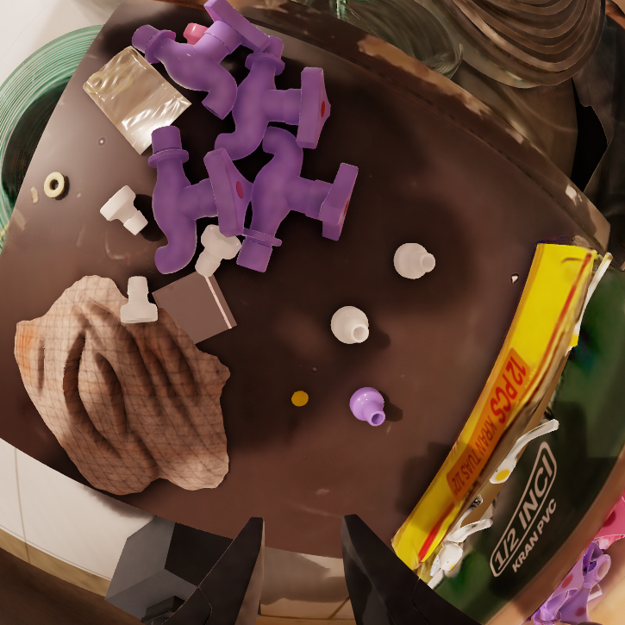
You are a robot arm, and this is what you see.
how far away is the surface at 238,102 from the camera in this shot
17.6 centimetres
Is the surface at 354,115 in excess of 10 centimetres from the lens?
yes
Depth check: which is nearer the camera, the white nozzle at 134,307 or the hose coil at 550,49?
the white nozzle
